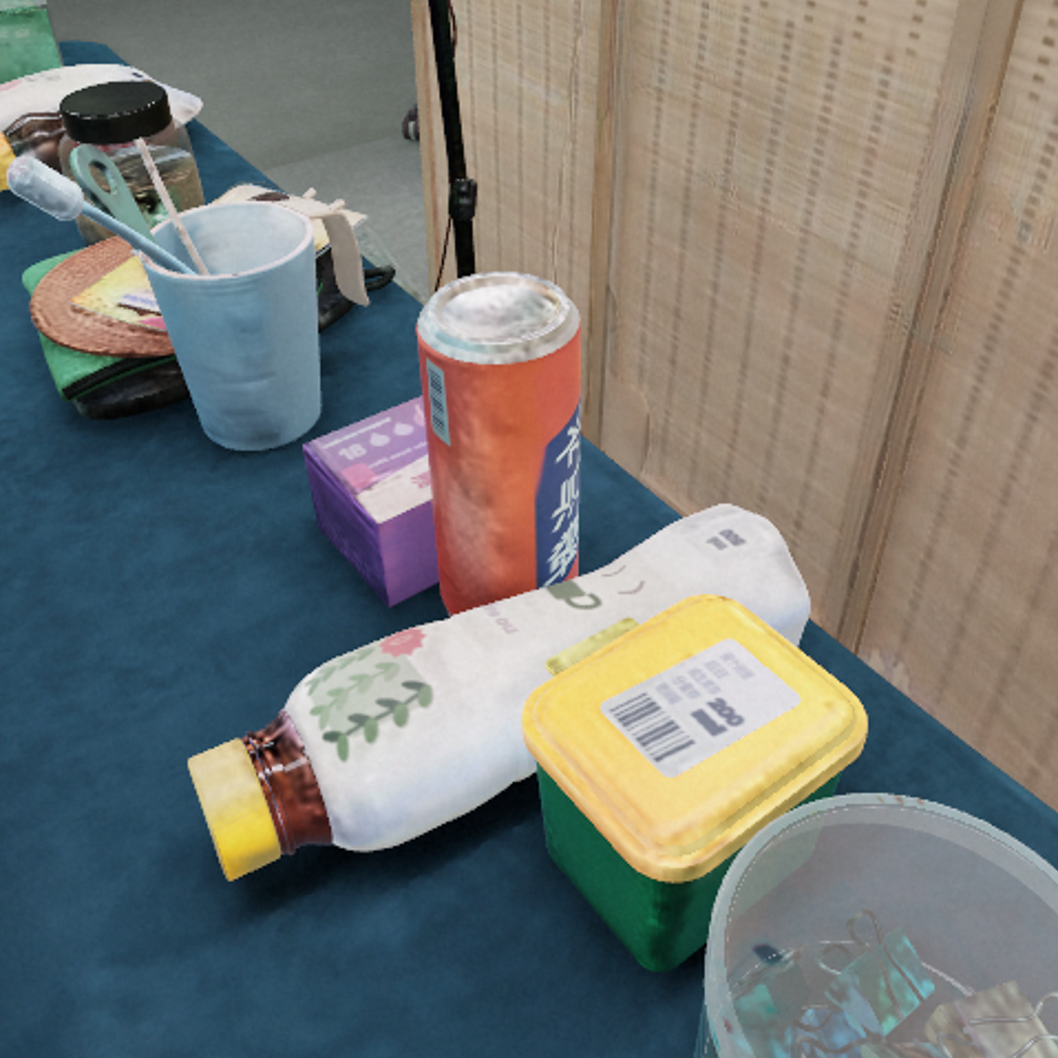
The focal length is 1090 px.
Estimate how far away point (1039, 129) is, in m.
0.88
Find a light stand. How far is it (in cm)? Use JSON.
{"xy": [464, 241], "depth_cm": 117.0}
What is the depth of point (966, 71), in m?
0.93
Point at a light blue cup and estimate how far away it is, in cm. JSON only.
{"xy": [244, 354], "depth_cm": 50.6}
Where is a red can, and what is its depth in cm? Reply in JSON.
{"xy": [473, 363], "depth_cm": 35.4}
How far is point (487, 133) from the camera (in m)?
1.68
